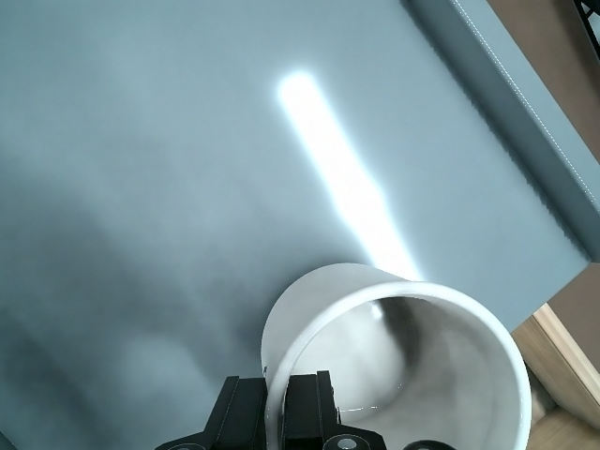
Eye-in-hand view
The surface at x=517, y=219 lies at a distance from the surface at x=121, y=406 of about 24.7cm.
The image puts the surface at x=517, y=219 at a depth of 25.5cm.
Measured from the camera, the surface at x=253, y=11 is 23.3cm away.
The surface at x=409, y=51 sits 24.4cm from the camera.
Of the surface at x=349, y=234 and the surface at x=304, y=449, the one sitting further away is the surface at x=349, y=234.
The distance from the camera to the surface at x=121, y=406 comes out to 23.2cm.
